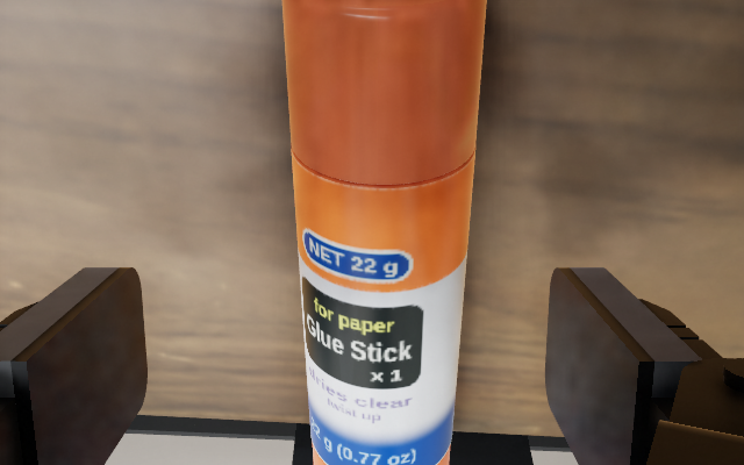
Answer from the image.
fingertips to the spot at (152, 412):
7.2 cm.
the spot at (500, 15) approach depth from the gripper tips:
1.5 cm.
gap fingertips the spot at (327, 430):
2.9 cm.
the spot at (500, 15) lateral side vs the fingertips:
Right.
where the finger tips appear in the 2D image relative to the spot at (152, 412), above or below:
Above.
